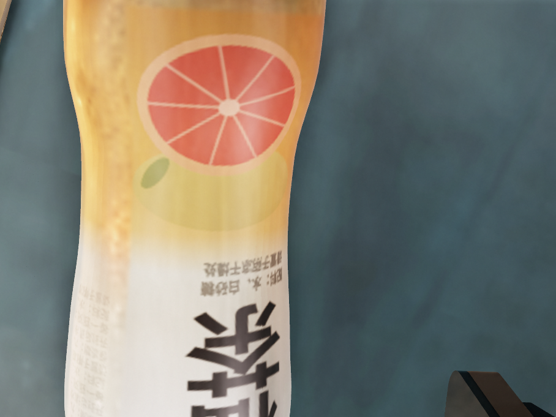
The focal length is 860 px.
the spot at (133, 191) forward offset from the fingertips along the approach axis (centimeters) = 7
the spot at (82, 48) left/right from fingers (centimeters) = left 3
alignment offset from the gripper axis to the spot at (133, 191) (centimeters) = left 2 / up 2
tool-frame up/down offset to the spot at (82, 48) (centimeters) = up 6
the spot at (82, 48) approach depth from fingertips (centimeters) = 7
